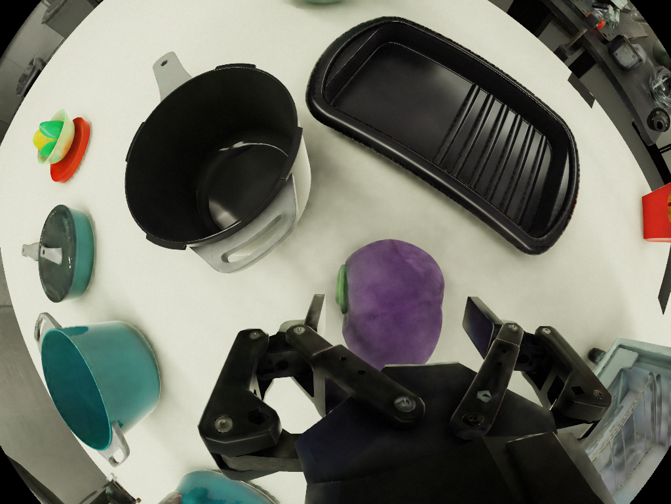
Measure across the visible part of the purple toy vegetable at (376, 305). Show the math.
Actual size ≈ 6.3 cm
Edge pixels: (340, 311), (443, 296)
Size in pixels = √((443 − 340)² + (311 − 296)²) = 104 px
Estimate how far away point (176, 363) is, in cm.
20.1
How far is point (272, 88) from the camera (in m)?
0.137
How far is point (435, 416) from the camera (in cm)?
6.4
